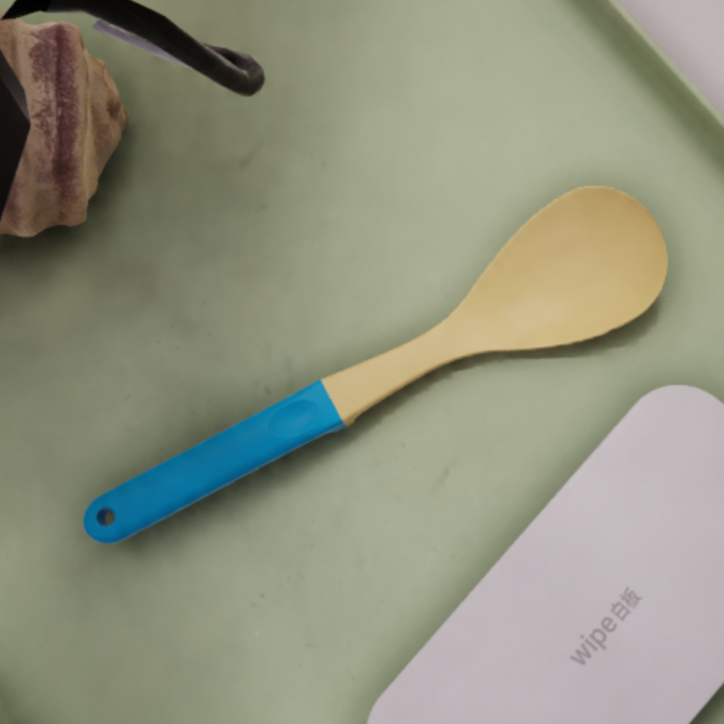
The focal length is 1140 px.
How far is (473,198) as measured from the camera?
13.24 inches

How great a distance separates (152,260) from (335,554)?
10.4 cm

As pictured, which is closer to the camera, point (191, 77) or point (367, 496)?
point (367, 496)

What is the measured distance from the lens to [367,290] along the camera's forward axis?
0.335 m

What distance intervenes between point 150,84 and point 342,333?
0.100 meters

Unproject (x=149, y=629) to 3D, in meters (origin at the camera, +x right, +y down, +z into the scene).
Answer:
(-0.061, 0.076, 0.325)

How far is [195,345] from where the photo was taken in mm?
338

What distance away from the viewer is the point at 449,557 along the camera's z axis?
31.9cm

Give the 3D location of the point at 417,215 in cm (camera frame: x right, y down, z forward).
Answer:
(1.6, -4.3, 33.7)

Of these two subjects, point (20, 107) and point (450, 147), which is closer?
point (20, 107)

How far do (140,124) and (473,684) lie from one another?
0.634 ft

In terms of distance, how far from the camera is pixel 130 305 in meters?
0.342

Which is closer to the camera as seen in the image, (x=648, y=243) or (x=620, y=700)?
(x=620, y=700)

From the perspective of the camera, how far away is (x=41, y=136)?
31.9cm

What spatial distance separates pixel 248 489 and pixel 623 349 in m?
0.114

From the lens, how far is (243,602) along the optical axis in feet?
1.060

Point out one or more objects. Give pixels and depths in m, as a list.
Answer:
- spoon (600, 240): 0.324 m
- white case (695, 534): 0.286 m

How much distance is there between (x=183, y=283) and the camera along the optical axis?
1.120 ft
